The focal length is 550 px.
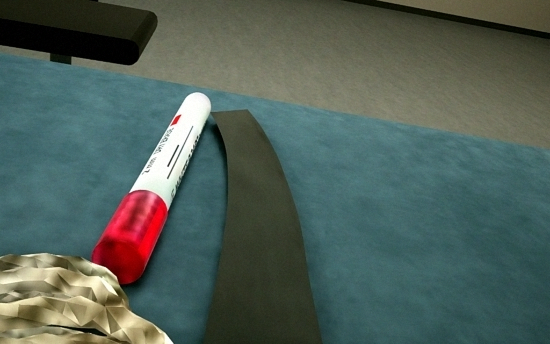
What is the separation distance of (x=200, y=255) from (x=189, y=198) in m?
0.038

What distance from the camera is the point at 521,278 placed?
8.28 inches

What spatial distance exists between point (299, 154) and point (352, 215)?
59 millimetres

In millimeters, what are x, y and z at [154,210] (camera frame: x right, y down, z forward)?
(-39, 13, 178)

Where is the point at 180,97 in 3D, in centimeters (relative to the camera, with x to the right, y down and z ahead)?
(-5.5, -4.4, 32.2)

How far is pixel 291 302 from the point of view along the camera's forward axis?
0.161 metres

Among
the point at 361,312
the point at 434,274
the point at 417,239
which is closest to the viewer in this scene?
the point at 361,312

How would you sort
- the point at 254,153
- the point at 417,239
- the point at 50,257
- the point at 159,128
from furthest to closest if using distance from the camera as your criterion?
the point at 159,128, the point at 254,153, the point at 417,239, the point at 50,257

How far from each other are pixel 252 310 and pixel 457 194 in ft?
0.502

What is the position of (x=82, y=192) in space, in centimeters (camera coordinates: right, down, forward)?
(-7.2, 0.8, 20.6)

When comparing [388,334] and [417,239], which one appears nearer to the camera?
[388,334]

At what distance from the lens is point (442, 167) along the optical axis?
0.299 metres

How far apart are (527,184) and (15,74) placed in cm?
28.8

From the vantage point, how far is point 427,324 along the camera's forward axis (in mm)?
174

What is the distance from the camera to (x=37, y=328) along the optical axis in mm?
132

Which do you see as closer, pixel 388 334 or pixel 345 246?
pixel 388 334

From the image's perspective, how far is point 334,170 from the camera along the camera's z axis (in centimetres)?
26.9

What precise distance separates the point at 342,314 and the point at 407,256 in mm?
50

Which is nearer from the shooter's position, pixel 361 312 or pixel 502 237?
pixel 361 312

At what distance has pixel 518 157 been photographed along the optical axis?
1.115 feet

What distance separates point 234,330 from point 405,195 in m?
0.136

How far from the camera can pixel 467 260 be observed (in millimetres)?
215

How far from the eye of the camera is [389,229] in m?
0.226
